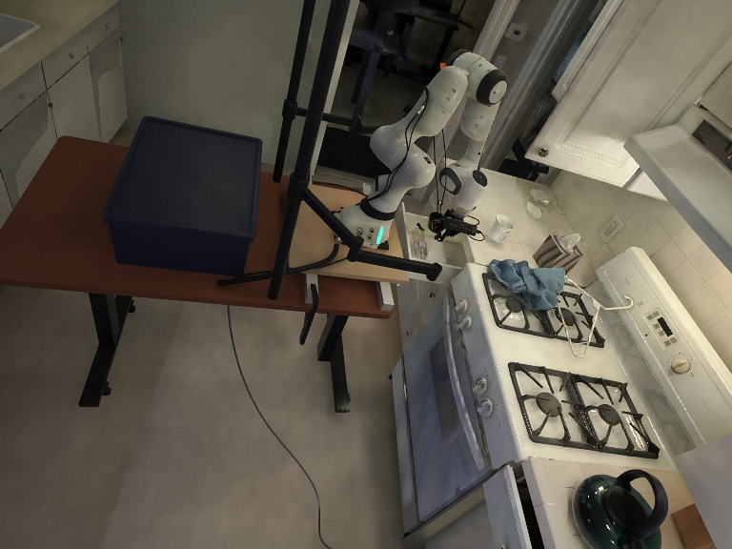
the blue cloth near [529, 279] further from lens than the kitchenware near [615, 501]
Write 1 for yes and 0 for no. 1
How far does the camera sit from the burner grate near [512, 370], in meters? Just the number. 1.38
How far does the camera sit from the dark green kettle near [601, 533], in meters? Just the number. 1.01
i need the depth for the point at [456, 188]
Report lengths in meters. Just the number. 1.61
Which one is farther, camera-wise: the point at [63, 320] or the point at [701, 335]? point at [63, 320]
